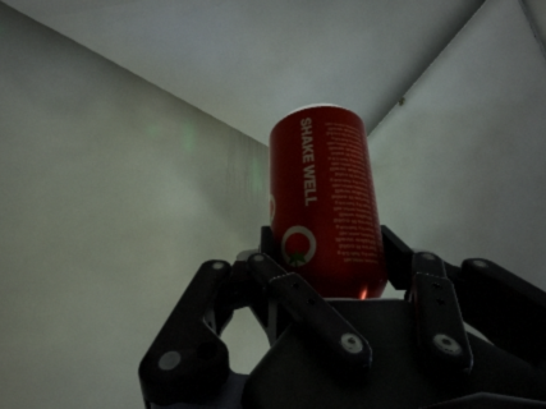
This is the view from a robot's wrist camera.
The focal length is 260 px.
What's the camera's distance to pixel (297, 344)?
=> Around 7.9 cm.
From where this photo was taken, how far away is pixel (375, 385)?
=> Around 6.7 cm.
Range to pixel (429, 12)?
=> Around 23.5 cm.
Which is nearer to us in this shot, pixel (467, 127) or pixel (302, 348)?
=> Pixel (302, 348).
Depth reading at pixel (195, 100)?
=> Around 32.7 cm.
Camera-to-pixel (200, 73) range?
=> Around 28.7 cm.
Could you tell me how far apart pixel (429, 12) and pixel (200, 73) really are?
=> Around 22.3 cm.
